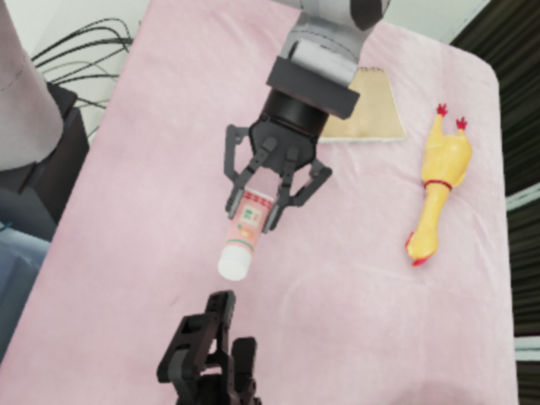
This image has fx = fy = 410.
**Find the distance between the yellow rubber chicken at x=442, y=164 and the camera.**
Along the camera's viewing axis, the yellow rubber chicken at x=442, y=164 is 70 cm out.

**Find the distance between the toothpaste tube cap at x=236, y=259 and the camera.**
Along the camera's viewing axis, the toothpaste tube cap at x=236, y=259 is 43 cm out.

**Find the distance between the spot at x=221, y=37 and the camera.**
Along the camera's viewing axis, the spot at x=221, y=37 is 73 cm out.

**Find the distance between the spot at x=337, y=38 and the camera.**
Along the camera's viewing axis, the spot at x=337, y=38 is 44 cm out.

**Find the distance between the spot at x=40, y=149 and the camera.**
Along the camera's viewing axis, the spot at x=40, y=149 is 55 cm out.

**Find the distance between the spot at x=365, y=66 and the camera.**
Along the camera's viewing axis, the spot at x=365, y=66 is 80 cm out.

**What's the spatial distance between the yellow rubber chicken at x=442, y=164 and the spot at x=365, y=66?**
A straight line from the yellow rubber chicken at x=442, y=164 to the spot at x=365, y=66 would be 24 cm long.

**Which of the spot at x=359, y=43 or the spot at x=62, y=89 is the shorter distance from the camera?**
Comparing the spot at x=359, y=43 with the spot at x=62, y=89, the nearer to the camera is the spot at x=359, y=43.

